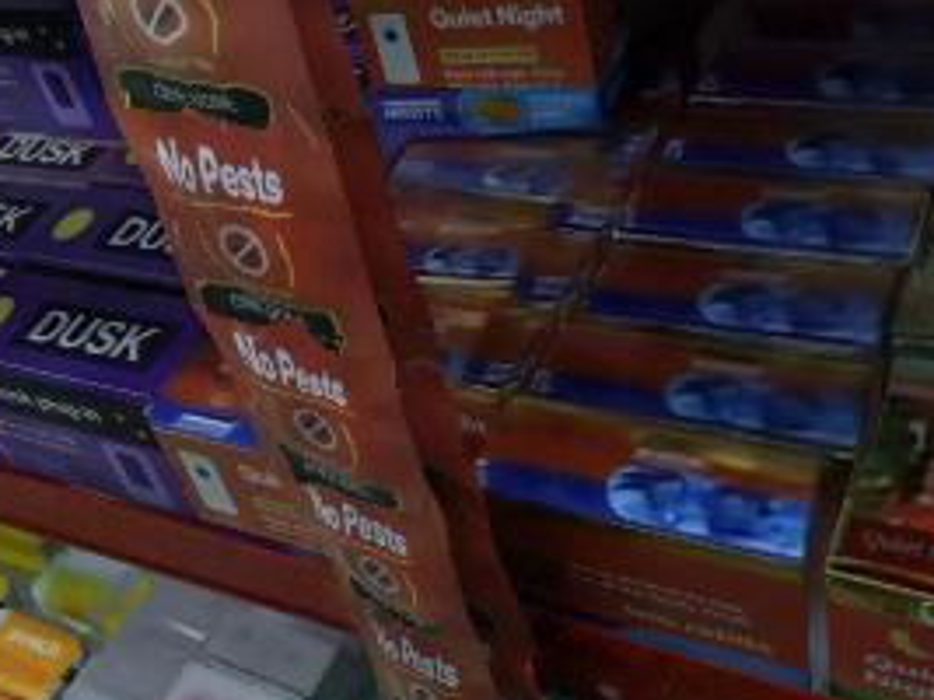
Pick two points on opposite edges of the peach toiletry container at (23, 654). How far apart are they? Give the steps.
Actual span ≈ 5.5 cm
Edge pixels: (3, 692), (42, 619)
Span in pixels = √((42 - 3)² + (692 - 619)²) = 83 px
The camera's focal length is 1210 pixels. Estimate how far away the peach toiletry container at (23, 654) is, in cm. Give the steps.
Depth = focal length · actual span / span in pixels = 1210 · 5.5 / 83 = 80.2 cm
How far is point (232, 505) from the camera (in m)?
0.506
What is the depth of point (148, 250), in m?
0.573
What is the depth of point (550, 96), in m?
0.540
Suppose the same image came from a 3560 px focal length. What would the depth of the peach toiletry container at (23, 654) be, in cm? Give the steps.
Depth = focal length · actual span / span in pixels = 3560 · 5.5 / 83 = 235.9 cm
